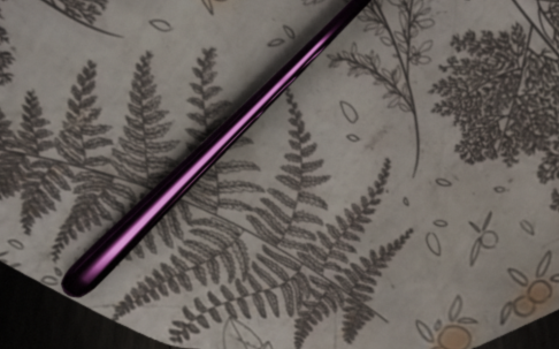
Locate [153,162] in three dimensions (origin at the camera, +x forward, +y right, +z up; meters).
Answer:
(0.259, -0.042, 0.004)

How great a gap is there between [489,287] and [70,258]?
6.00 inches

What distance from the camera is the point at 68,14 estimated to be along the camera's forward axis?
0.24m

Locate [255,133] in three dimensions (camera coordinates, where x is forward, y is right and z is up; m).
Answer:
(0.259, -0.008, 0.014)

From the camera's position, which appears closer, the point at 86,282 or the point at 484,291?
the point at 86,282

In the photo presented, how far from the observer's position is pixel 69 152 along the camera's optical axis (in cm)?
25.5

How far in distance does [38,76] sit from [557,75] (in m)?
0.17

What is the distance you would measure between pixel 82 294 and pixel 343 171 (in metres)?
0.10

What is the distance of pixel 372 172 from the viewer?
26.8cm

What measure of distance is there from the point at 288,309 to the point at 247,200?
0.148 feet

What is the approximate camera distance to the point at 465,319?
11.50 inches

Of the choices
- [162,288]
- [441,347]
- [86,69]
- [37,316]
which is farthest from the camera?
[441,347]

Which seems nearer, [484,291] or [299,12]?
[299,12]

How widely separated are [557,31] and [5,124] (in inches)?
7.30

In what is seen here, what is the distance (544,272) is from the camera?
0.949 ft

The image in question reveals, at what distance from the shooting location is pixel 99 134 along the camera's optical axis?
0.25m

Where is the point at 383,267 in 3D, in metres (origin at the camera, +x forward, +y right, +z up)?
(0.281, 0.038, -0.034)

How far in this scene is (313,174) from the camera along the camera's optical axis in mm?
266

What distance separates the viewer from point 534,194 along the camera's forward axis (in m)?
0.28

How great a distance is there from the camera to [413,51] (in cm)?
25.6

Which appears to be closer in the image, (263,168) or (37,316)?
(37,316)

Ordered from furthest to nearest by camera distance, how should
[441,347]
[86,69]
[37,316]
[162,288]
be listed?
[441,347]
[162,288]
[86,69]
[37,316]

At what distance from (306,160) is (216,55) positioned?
0.155 ft
